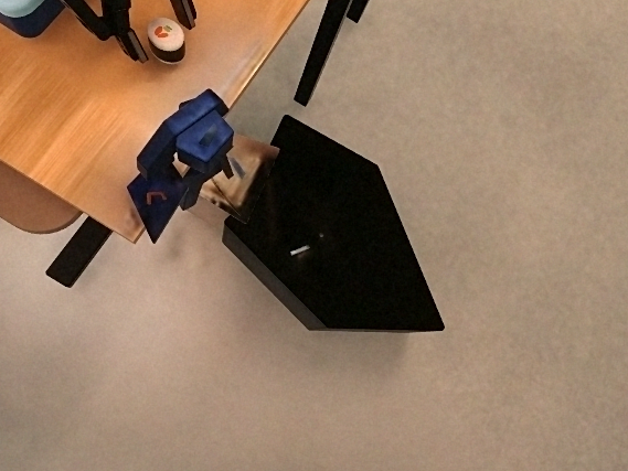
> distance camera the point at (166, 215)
That's 489mm.
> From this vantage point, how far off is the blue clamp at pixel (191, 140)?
That's 446mm.
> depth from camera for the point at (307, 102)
1284mm.
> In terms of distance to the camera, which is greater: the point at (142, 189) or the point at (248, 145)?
It would be the point at (248, 145).
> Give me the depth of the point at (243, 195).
Roughly 1026mm.
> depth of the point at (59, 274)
Looks like 1067mm.
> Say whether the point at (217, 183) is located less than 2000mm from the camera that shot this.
Yes
